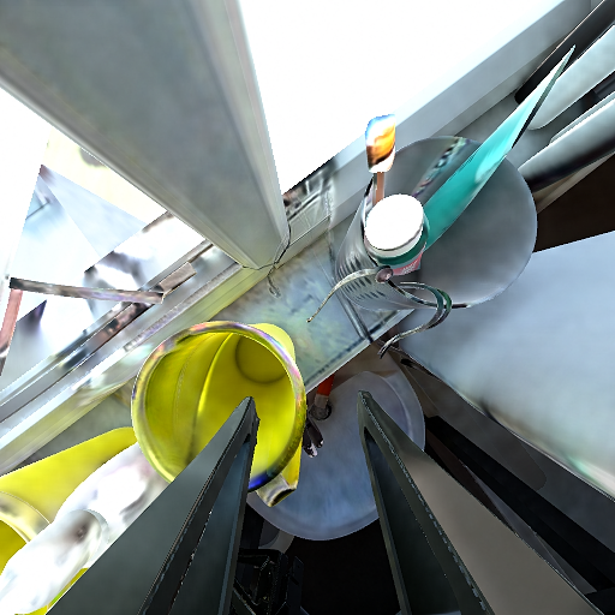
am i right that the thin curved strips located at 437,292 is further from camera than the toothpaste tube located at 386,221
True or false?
true
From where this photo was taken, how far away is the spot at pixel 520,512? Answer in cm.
Somewhere near 39.0 centimeters.
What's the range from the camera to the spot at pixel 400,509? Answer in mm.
The spot at pixel 400,509 sits about 67 millimeters away.
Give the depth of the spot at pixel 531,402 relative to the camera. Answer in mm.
Roughly 93 millimeters.
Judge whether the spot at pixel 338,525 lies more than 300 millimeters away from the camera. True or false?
true
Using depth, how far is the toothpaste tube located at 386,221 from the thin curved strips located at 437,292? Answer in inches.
Close to 2.4 inches.
